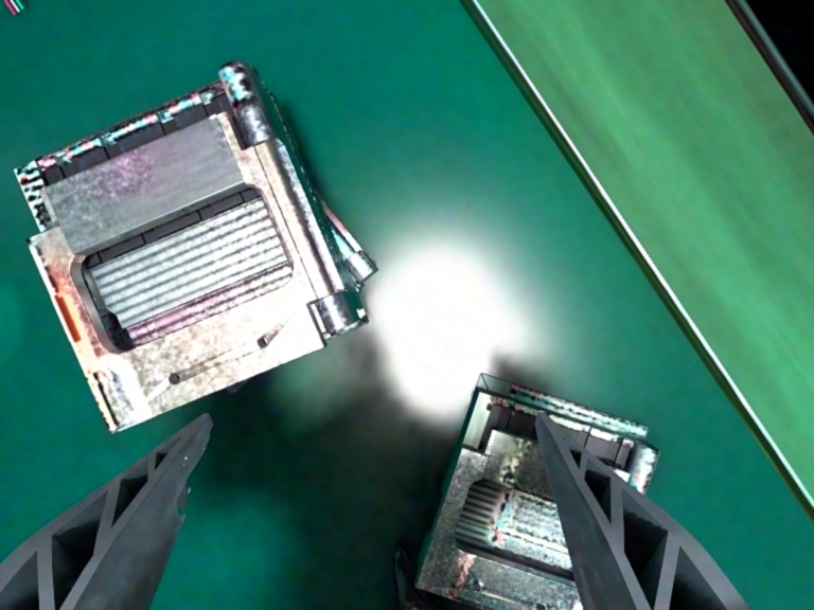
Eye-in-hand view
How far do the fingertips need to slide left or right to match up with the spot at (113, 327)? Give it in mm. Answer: 84 to the left
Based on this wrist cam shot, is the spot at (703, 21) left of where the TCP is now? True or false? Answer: false
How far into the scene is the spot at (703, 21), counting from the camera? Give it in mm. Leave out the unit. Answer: 196
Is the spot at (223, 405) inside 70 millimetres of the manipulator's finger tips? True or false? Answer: false
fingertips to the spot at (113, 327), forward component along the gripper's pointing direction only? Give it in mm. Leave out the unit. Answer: 37
